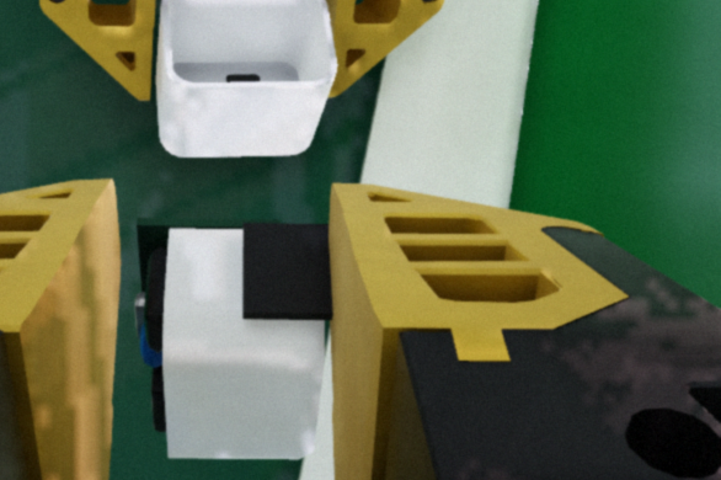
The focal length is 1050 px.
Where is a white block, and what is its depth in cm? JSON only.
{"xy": [240, 383], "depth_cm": 13.5}
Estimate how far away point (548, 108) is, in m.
0.313
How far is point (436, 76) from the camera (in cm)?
30.1
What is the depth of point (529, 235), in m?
0.104
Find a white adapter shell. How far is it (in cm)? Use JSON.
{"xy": [222, 64], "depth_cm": 26.8}
